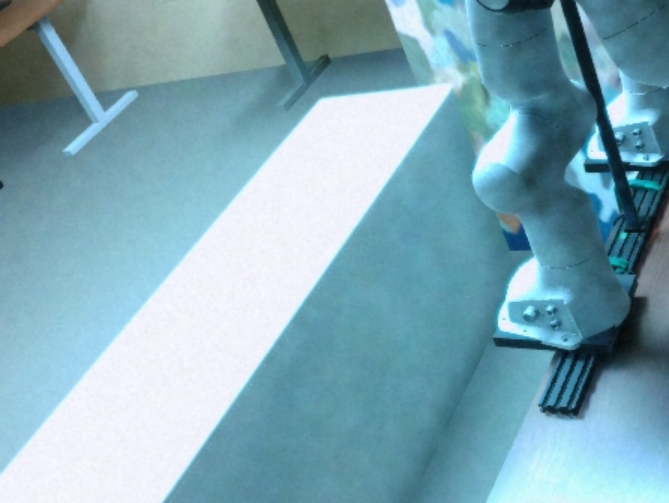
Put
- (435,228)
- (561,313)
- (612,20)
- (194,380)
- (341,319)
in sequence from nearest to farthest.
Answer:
(612,20) → (561,313) → (194,380) → (341,319) → (435,228)

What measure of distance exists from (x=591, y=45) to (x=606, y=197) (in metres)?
0.50

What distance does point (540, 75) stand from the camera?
1.23 m

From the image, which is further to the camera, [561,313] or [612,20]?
[561,313]

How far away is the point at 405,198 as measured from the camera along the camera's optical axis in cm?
236.2

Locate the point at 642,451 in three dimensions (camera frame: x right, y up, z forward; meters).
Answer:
(0.444, -0.288, 1.298)

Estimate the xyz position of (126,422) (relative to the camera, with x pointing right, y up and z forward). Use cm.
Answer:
(-42.4, -35.0, 190.5)

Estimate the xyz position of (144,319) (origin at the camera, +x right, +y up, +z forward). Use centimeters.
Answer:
(-44.7, -16.0, 220.6)

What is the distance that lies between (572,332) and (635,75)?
0.54 m

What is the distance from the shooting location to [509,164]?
4.134ft

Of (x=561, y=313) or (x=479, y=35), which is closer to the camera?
(x=479, y=35)

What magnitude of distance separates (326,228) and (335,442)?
501mm

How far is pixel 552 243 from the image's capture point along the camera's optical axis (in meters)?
1.39

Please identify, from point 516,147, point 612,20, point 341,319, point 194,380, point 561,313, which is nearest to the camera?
point 612,20

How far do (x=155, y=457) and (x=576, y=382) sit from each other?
2.711ft

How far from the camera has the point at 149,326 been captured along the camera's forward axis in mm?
2171

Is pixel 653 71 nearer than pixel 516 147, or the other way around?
pixel 653 71

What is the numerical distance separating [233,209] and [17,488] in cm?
91.7

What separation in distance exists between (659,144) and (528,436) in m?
0.69

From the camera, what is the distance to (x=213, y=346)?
78.77 inches

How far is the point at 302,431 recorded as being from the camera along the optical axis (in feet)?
6.59

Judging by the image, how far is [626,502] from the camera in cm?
124.2

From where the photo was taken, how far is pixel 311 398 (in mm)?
2036
